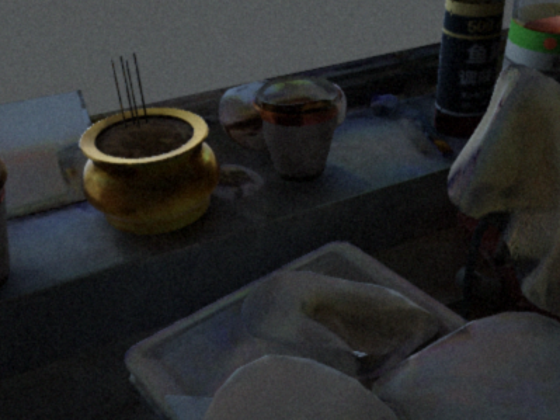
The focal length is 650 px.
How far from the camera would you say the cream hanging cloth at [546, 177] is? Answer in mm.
Around 403 millimetres.

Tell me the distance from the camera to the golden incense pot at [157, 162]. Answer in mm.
Around 502 millimetres.

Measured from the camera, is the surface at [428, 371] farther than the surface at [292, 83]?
No.

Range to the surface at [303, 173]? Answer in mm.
Around 592 millimetres.

